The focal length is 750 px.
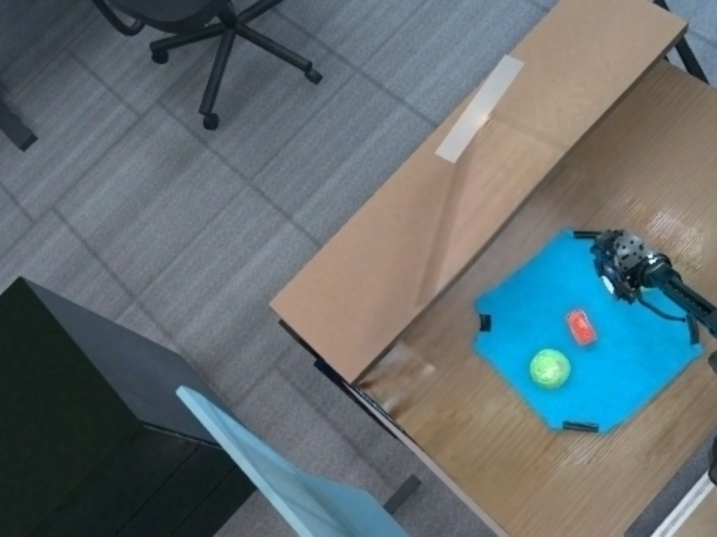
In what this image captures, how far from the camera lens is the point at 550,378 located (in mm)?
1177

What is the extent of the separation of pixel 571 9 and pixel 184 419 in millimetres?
1130

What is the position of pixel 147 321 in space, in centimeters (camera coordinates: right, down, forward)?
(-63.8, 16.0, 229.3)

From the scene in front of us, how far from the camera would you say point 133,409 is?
56.20 inches

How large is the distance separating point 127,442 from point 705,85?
1.219m

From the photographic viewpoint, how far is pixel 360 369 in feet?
3.806

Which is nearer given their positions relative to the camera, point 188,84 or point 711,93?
point 711,93

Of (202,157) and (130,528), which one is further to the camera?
(202,157)

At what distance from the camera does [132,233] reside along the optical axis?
2.421 meters

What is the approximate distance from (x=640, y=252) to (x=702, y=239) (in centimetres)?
31.8

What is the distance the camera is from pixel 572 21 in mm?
1271

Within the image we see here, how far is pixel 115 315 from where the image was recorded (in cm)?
233.1

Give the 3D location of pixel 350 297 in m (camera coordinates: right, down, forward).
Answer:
(-0.013, 0.047, 1.206)

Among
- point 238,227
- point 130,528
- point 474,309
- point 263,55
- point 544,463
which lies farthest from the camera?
point 263,55

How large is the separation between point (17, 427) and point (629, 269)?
116.4 centimetres

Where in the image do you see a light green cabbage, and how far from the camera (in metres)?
(550,370), 1.178 metres

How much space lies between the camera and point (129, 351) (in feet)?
5.815

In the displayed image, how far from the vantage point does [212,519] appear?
1.911 meters
